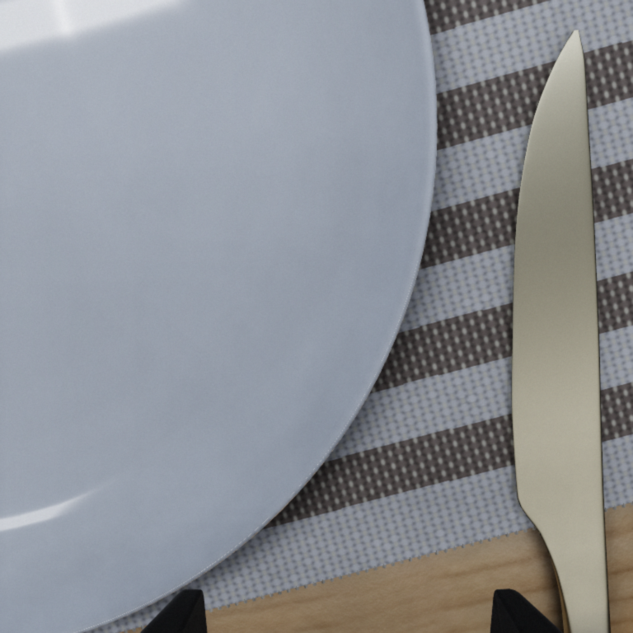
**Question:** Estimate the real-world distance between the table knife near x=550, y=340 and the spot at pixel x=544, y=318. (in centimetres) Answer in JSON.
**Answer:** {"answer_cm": 0.5}

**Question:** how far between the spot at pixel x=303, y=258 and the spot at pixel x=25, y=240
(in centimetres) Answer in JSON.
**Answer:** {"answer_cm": 5.8}

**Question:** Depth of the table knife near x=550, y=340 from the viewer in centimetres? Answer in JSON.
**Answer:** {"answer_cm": 15.1}

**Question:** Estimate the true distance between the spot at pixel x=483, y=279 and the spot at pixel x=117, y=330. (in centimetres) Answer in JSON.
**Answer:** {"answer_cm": 7.7}

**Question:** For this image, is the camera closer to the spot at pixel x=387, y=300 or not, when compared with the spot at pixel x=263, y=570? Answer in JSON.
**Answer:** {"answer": true}

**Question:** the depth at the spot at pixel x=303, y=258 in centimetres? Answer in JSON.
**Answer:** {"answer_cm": 14.5}

